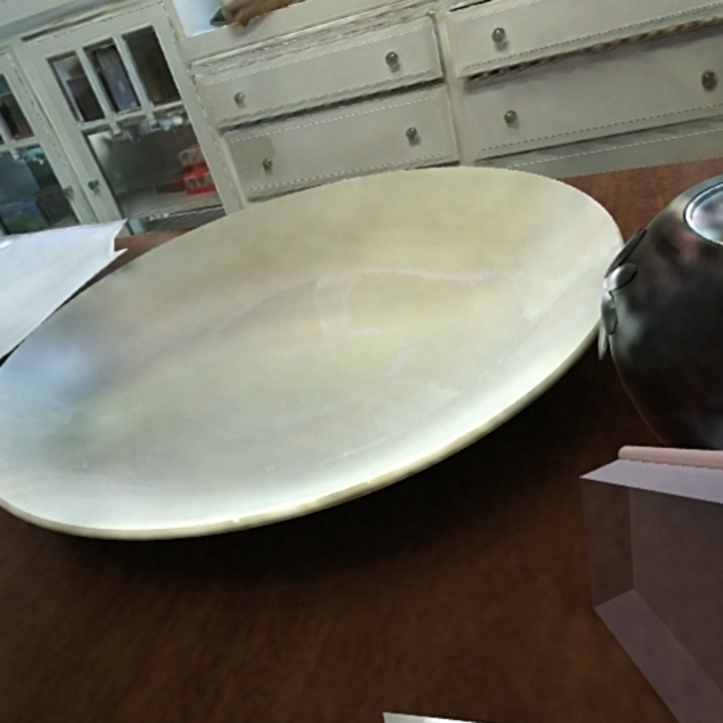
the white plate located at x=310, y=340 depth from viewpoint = 0.224 metres
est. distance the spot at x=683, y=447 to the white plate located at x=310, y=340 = 0.135 metres
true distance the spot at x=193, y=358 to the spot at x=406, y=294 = 0.086 metres
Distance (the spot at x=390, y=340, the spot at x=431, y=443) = 0.076 metres
